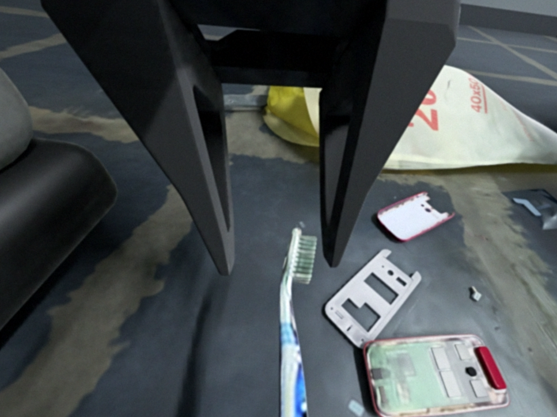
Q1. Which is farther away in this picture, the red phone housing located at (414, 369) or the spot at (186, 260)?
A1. the spot at (186, 260)

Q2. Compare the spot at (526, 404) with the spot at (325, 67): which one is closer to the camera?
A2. the spot at (325, 67)

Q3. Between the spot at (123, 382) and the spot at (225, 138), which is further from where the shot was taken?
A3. the spot at (123, 382)

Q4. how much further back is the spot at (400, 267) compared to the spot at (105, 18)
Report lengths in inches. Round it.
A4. 8 inches

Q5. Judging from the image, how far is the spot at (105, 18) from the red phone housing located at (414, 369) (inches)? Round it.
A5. 10 inches

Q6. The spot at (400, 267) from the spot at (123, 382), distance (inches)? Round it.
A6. 10 inches

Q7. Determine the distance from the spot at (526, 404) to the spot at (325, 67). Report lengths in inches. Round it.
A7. 11 inches

